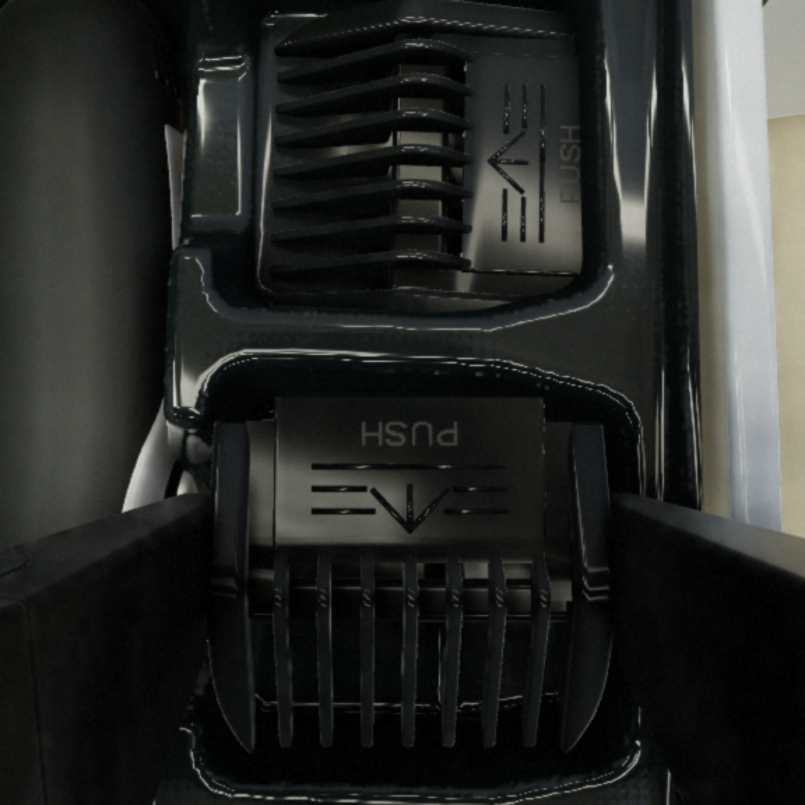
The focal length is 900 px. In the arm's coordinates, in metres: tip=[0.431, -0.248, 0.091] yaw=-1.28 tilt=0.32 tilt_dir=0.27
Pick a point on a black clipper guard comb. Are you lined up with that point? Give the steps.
Black clipper guard comb: at (515, 67)
Going straight down, the gripper lands at: (395, 528)
Error right in the picture ≈ 0.018 m
Error up in the picture ≈ 0.067 m
Picture right, in the arm's axes = (cos(yaw), sin(yaw)) = (cos(-1.28), sin(-1.28)) = (0.287, -0.958)
Picture up, in the arm's axes = (-sin(yaw), cos(yaw)) = (0.958, 0.287)
Move = error right * picture right + error up * picture up = 0.018 * (0.287, -0.958) + 0.067 * (0.958, 0.287) = (0.069, 0.002) m
Goal = tip + move = (0.431, -0.248) + (0.069, 0.002) = (0.500, -0.246) m
Length of the move = sqrt(0.069^2 + 0.002^2) = 0.069 m
Lined up (within 0.02 m)? 0.069 >= 0.02, so no
